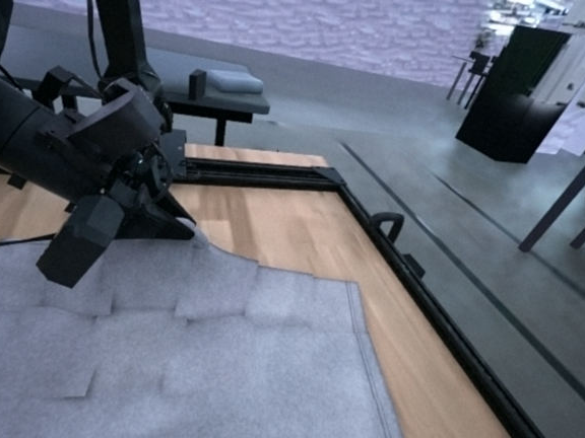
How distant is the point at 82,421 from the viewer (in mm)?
242

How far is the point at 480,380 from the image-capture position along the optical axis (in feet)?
1.14

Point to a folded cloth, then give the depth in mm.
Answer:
(239, 83), 1164 mm

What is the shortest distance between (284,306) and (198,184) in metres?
0.30

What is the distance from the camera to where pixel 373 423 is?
29.3 centimetres

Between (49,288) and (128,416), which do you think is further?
(49,288)

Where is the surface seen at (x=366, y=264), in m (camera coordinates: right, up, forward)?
(0.114, -0.070, 0.492)

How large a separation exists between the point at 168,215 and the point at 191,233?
0.100 feet

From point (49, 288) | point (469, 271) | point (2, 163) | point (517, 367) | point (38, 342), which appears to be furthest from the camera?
point (469, 271)

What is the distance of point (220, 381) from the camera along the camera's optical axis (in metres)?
0.29

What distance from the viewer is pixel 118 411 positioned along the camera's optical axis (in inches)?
9.96

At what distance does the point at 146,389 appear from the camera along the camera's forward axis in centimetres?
27.1

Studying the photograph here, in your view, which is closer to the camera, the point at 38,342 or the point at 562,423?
the point at 38,342

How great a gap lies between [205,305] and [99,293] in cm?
10.3

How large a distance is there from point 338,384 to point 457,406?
13.1 centimetres

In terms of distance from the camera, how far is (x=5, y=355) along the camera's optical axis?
0.27 m

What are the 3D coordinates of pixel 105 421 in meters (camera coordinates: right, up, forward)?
(-0.148, -0.160, 0.246)

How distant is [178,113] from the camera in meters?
1.09
